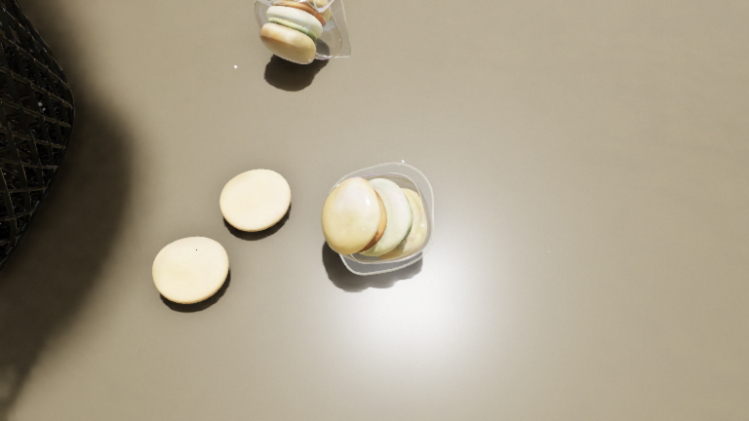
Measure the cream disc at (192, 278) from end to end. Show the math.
Physical span ≈ 2.2 cm
Edge pixels: (183, 238), (198, 302)
Apparent span = √((198 - 183)² + (302 - 238)²) = 66 px
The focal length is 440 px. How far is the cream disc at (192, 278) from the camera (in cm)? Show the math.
Depth = focal length · physical span / apparent span = 440 · 2.2 / 66 = 14.7 cm
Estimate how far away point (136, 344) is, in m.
0.136
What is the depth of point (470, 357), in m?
0.134
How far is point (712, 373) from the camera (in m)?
0.132
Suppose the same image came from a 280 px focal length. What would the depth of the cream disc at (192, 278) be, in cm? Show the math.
Depth = focal length · physical span / apparent span = 280 · 2.2 / 66 = 9.3 cm
